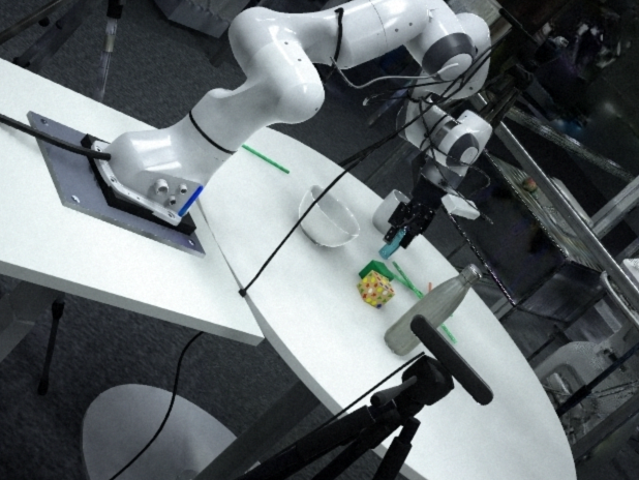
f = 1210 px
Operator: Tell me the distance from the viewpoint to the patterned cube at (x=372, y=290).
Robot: ~268 cm
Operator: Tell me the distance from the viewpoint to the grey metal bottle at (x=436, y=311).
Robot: ~255 cm
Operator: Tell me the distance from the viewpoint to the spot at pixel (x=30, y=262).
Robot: ~182 cm
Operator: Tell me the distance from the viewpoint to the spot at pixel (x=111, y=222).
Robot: ~209 cm
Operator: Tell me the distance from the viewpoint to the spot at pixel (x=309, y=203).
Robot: ~268 cm
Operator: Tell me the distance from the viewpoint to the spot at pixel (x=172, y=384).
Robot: ~335 cm
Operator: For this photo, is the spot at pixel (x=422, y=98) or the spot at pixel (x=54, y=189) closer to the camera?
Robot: the spot at pixel (x=54, y=189)
